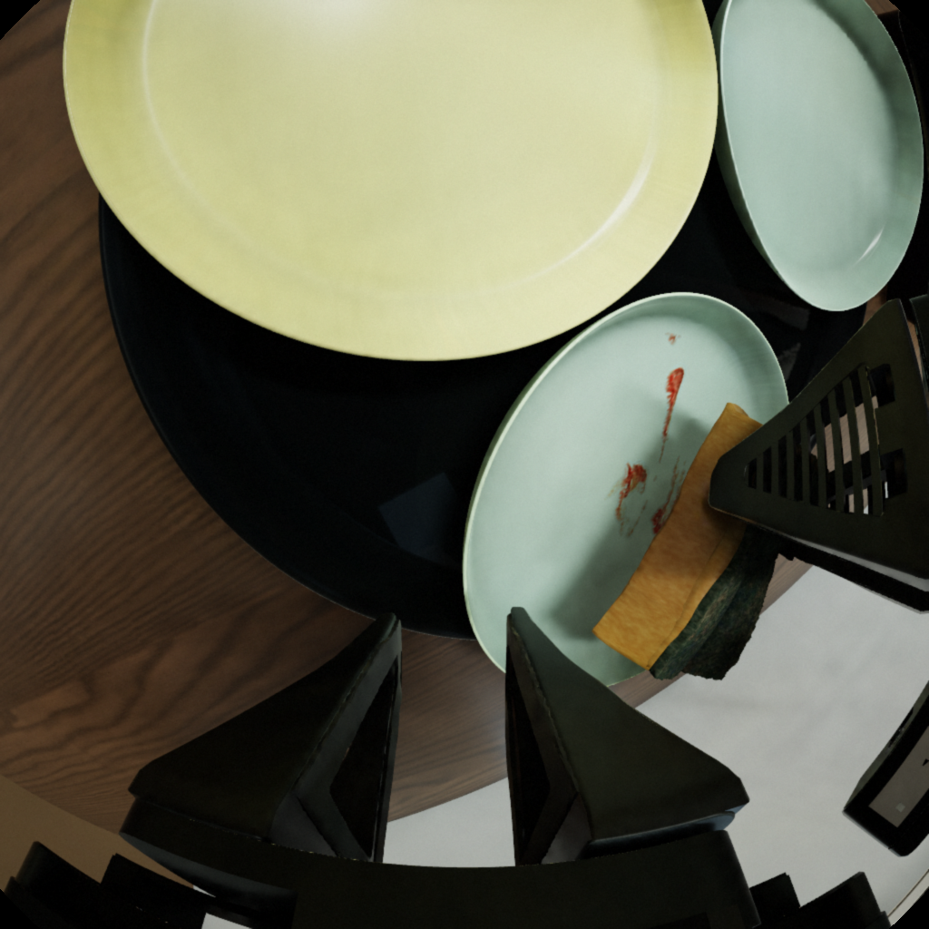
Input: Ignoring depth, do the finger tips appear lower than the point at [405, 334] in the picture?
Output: Yes.
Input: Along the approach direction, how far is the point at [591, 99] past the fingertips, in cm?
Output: About 4.9 centimeters along the axis.
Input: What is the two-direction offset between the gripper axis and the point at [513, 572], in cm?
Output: The gripper should go 2.3 centimeters to the right and 2.1 centimeters down.
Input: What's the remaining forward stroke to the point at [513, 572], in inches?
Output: Around 2.2 inches forward.
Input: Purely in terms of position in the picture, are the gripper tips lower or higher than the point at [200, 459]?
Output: In the picture, the gripper tips appear lower than the point at [200, 459].
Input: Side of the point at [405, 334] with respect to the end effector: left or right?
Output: Easy: left.
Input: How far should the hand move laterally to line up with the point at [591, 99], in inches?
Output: Just about 1.7 inches to the right.
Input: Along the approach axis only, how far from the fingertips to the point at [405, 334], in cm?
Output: About 2.6 centimeters.
